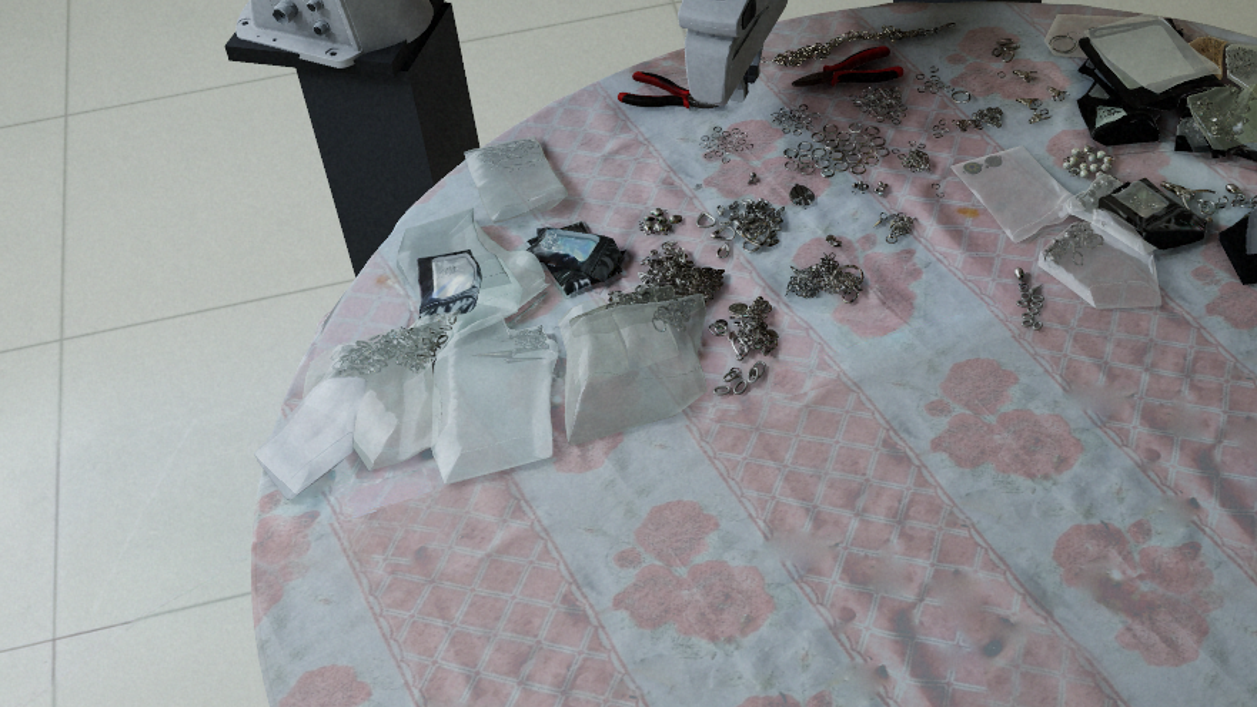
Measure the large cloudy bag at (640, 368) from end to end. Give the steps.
True span: about 12.0 cm
Edges: (565, 380), (698, 360)
Span in the image = sqrt((698 - 565)^2 + (380 - 360)^2) = 134 px
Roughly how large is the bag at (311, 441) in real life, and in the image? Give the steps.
True span: about 12.2 cm
Edges: (274, 483), (367, 380)
Span in the image = sqrt((367 - 274)^2 + (483 - 380)^2) = 139 px
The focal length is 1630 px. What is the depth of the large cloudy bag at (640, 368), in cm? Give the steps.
Depth = focal length * true span / span in the image = 1630 * 12.0 / 134 = 146.0 cm
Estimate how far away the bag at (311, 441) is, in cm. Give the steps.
Depth = focal length * true span / span in the image = 1630 * 12.2 / 139 = 143.1 cm
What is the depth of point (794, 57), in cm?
179.6
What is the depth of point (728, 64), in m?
1.579
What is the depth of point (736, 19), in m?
1.554
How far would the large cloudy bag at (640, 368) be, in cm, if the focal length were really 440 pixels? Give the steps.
Depth = focal length * true span / span in the image = 440 * 12.0 / 134 = 39.4 cm
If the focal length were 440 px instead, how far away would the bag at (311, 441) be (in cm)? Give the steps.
Depth = focal length * true span / span in the image = 440 * 12.2 / 139 = 38.6 cm
